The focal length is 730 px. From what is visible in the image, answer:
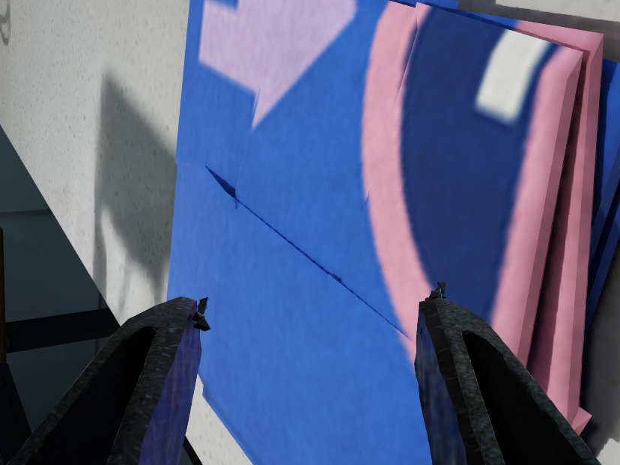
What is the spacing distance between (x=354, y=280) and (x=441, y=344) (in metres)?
0.123

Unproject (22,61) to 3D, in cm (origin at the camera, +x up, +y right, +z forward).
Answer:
(14.5, -24.5, 62.3)

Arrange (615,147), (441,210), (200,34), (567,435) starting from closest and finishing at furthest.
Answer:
(567,435) < (615,147) < (441,210) < (200,34)

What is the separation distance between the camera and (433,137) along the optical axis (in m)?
0.183

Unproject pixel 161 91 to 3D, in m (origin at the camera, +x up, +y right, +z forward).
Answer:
(0.072, -0.076, 0.375)

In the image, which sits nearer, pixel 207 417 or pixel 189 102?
pixel 189 102

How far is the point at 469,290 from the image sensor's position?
0.173 meters

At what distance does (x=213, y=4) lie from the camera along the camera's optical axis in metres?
0.280

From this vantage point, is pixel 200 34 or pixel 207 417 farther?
pixel 207 417

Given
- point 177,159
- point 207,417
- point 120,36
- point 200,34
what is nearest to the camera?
point 200,34

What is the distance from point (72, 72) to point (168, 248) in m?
0.189

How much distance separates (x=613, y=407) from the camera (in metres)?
0.169

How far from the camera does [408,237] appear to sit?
7.50 inches

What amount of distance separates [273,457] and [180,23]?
0.207m

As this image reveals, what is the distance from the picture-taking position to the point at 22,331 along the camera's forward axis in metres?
1.433

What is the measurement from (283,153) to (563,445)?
0.180 m

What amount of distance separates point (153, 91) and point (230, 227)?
14.8cm

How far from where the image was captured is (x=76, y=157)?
512 millimetres

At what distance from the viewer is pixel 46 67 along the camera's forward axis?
0.558 metres

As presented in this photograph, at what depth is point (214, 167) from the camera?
0.948ft

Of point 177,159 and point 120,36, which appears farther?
point 120,36

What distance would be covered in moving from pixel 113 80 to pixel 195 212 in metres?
0.171

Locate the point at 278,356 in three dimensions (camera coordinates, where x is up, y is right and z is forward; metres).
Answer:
(-0.041, -0.010, 0.243)
